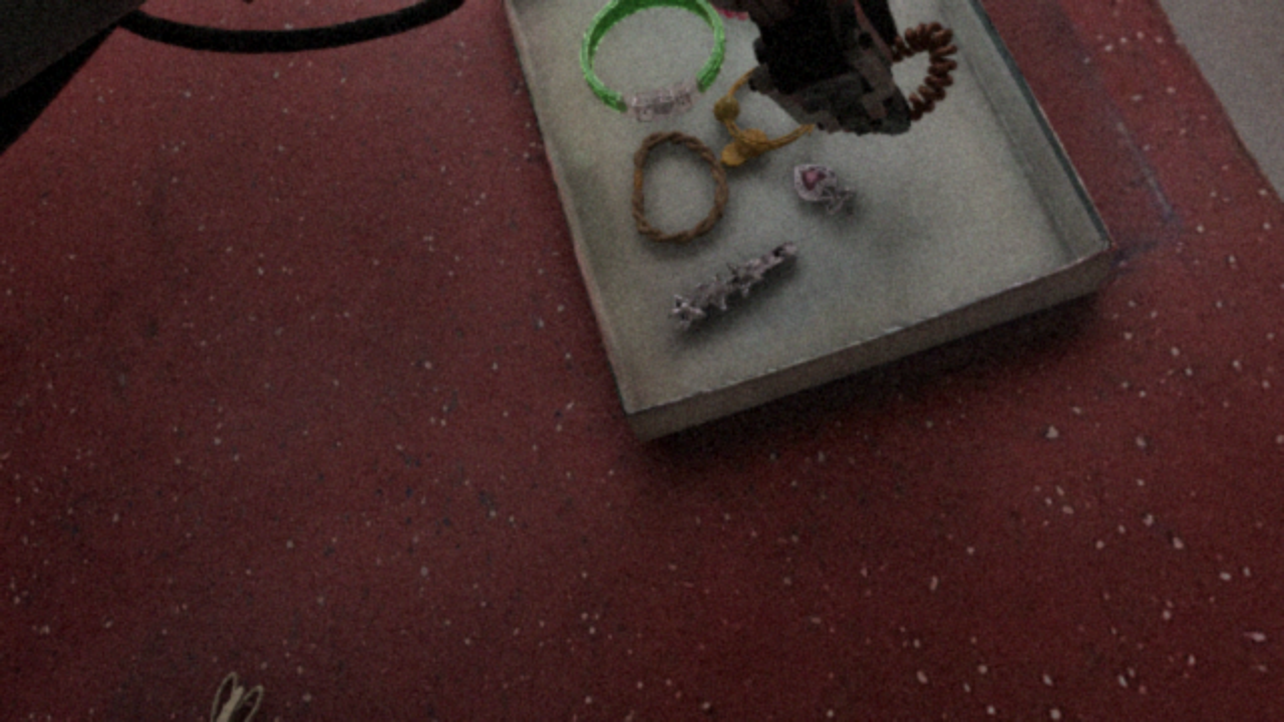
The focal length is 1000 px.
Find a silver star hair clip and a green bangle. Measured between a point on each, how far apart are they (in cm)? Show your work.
Silver star hair clip: pixel (711, 291), depth: about 45.4 cm
Green bangle: pixel (679, 99), depth: about 49.7 cm
Offset across the image: about 10.0 cm
Depth offset = 49.7 - 45.4 = 4.3 cm
Total distance = sqrt(offset across the image^2 + depth offset^2) = sqrt(10.0^2 + 4.3^2) = 10.9 cm
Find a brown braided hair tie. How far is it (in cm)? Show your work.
Location: (640, 225)
Edge pixels: (634, 184), (727, 191)
Size in the image = sqrt((727 - 634)^2 + (191 - 184)^2) = 93 px
Real size: about 4.6 cm
Distance from the camera = focal length * real size / size in the image = 1000 * 4.6 / 93 = 49.5 cm
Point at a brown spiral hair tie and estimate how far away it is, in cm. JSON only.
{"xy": [921, 43], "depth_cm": 42.1}
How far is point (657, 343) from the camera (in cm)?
46.5
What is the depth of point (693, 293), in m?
0.471
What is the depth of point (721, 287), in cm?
45.6
